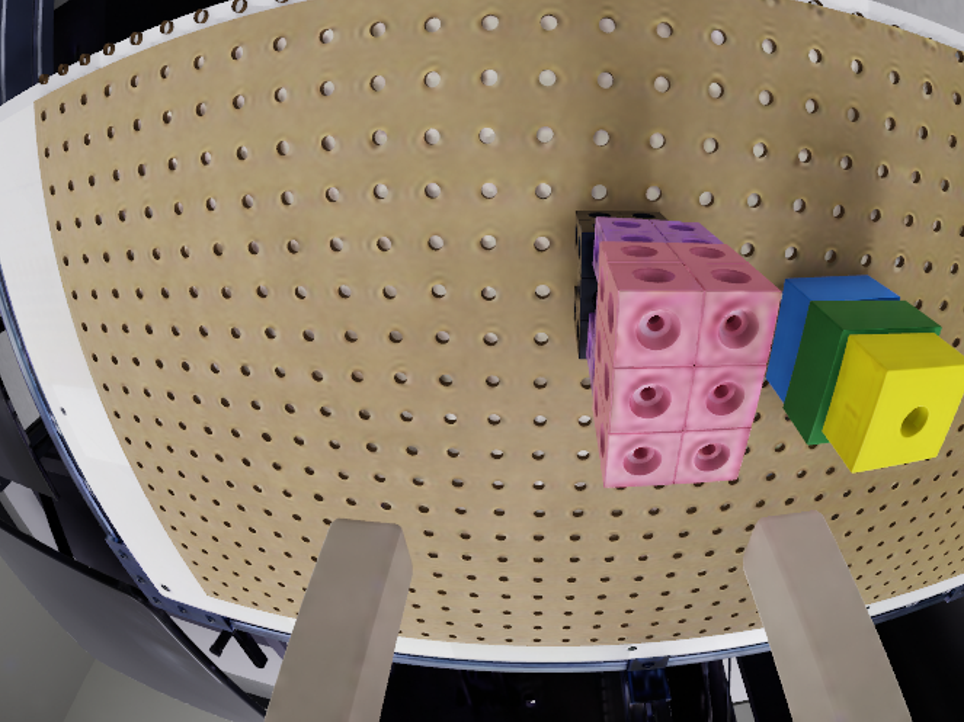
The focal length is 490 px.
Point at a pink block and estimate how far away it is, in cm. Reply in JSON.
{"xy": [708, 356], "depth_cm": 11.6}
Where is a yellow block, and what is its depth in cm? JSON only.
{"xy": [878, 400], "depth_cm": 15.4}
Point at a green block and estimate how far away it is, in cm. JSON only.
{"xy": [822, 315], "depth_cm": 19.3}
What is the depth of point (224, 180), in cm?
21.0
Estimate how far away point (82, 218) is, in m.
0.21
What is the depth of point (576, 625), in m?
0.37
